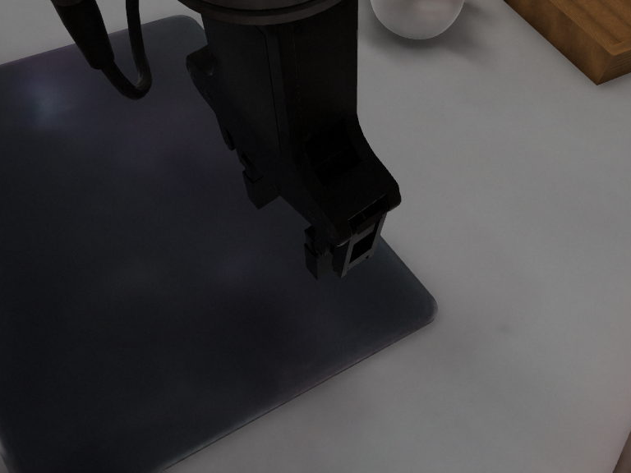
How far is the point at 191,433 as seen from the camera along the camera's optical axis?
0.344m

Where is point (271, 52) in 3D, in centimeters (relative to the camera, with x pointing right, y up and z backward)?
(-1.1, 4.6, -20.2)

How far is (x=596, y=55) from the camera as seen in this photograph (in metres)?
0.526

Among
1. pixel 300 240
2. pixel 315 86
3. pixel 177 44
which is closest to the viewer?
pixel 315 86

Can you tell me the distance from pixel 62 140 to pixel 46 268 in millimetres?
84

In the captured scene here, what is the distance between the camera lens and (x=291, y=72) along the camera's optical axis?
0.676 ft

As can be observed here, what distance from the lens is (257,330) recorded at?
1.246 ft

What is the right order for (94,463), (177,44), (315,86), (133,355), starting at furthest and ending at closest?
(177,44), (133,355), (94,463), (315,86)

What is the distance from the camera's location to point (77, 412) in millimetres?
342

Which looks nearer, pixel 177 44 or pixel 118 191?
pixel 118 191

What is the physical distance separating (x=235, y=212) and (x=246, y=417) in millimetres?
115

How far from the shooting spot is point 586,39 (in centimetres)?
52.9

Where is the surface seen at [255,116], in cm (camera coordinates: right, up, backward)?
(-1.8, 3.7, -24.5)

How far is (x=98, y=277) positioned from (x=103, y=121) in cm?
10.5

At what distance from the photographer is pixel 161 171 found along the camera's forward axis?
16.96 inches

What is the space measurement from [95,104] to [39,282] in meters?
0.123

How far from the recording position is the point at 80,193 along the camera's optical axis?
0.414 metres

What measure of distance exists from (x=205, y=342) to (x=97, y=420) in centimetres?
5.9

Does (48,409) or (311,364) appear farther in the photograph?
(311,364)

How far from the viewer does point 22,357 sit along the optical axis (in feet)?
1.161

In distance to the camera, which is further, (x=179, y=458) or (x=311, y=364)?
(x=311, y=364)

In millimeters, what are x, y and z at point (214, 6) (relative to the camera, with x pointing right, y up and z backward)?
(-23, 52, -181)

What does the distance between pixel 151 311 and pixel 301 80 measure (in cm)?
19.6
